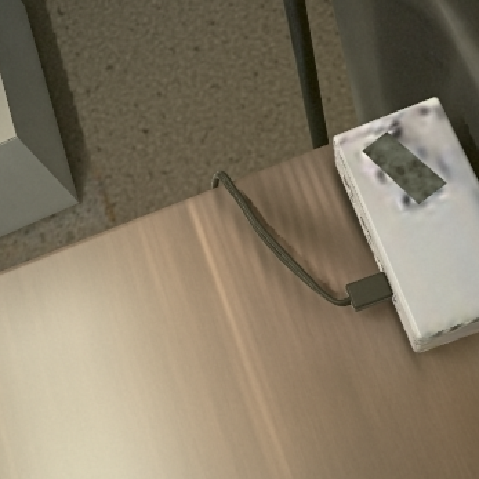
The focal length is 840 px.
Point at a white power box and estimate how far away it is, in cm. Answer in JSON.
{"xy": [460, 254], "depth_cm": 50.1}
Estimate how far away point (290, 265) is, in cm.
55.8
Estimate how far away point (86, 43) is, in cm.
170.0
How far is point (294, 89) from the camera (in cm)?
156.9
